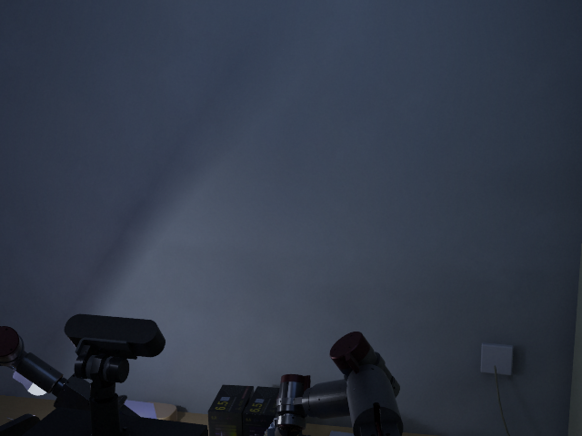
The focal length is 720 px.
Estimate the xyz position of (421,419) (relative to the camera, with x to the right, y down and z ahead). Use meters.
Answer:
(0.404, 0.624, 2.243)

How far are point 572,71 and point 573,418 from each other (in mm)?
971

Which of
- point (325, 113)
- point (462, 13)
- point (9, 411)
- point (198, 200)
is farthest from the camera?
point (9, 411)

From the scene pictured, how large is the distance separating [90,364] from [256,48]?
1.27 metres

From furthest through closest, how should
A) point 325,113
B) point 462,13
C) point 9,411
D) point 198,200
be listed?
point 9,411, point 198,200, point 325,113, point 462,13

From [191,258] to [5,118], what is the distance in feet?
2.48

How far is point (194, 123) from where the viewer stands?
7.226 ft

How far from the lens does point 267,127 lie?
2156 millimetres

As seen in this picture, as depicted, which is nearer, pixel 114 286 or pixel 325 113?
pixel 325 113

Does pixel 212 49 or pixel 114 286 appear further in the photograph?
pixel 114 286

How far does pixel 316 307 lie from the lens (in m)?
2.24

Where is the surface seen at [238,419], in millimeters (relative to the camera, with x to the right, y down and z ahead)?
(-143, 552, 1986)

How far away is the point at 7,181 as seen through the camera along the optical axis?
2.38 metres

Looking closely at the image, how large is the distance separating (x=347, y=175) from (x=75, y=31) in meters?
0.95

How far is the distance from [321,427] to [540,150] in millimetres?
1078

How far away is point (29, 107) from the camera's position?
90.97 inches

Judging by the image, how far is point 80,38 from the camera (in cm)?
222.5

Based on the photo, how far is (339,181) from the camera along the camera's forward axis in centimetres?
214.3

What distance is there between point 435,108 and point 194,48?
730mm

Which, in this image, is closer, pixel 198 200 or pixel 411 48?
pixel 411 48

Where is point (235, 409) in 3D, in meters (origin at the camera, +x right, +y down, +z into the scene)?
(-0.152, 0.530, 2.005)

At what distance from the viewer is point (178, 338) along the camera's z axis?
7.767 feet

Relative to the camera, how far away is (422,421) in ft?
7.36
